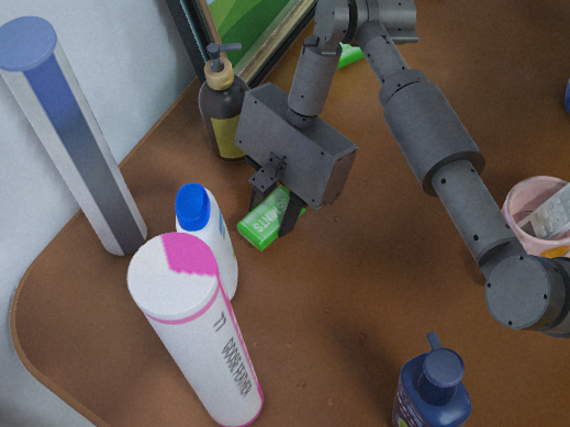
[request] Need the closer of the white blue cylinder at column 58, row 114 and point column 523, row 285 to the camera.
[reply] point column 523, row 285
[request] distance camera the pink white cylinder at column 231, row 381
(in cm) Leave out the unit.
[reply] 74.4
[request] How far would I have to move to get from the pink white cylinder at column 231, row 381 to the white blue cylinder at column 58, row 114 in a straight line, in cm? Leave out the unit.
[reply] 32.7
[request] Which one is more in the foreground, point column 253, row 77 or point column 170, row 257?
[reply] point column 170, row 257
